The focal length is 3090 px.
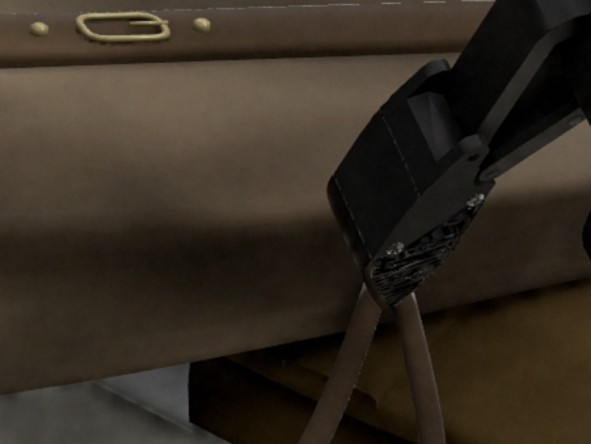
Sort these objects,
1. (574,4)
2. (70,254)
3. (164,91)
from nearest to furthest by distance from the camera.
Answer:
1. (574,4)
2. (70,254)
3. (164,91)

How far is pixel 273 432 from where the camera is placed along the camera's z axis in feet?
2.946

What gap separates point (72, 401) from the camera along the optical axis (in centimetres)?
91.9

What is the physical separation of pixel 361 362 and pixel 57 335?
0.269 feet

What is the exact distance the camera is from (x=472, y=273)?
0.883 metres

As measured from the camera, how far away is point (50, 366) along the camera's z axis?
828 millimetres

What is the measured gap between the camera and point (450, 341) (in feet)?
2.898

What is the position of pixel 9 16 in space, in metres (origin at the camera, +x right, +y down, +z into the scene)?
(-0.084, -0.061, 0.916)

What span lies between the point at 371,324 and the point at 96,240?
0.085 meters

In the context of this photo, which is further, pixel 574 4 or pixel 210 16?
pixel 210 16

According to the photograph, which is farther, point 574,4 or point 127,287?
point 127,287

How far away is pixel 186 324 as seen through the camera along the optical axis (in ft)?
2.754

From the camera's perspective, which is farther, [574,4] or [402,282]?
[402,282]

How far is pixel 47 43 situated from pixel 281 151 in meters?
0.084

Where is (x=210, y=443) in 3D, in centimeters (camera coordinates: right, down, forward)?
(-2.5, 6.5, 90.7)

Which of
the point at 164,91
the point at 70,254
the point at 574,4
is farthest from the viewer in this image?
the point at 164,91

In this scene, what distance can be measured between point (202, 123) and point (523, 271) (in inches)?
4.10

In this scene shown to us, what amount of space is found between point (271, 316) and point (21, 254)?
3.29 inches

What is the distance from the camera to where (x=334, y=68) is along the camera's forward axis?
927mm

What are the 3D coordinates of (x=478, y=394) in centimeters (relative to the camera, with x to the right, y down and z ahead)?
(5.1, 4.8, 86.1)

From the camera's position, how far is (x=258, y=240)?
32.79 inches

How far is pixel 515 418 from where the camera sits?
850mm

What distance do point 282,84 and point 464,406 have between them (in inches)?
4.62
